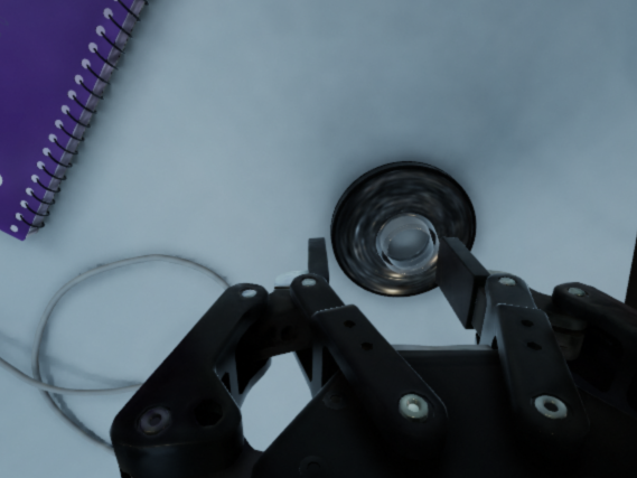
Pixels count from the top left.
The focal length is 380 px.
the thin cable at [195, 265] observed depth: 22cm
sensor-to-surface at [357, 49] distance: 18cm
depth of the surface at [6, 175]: 19cm
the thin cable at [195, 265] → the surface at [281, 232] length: 5cm
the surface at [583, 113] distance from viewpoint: 19cm
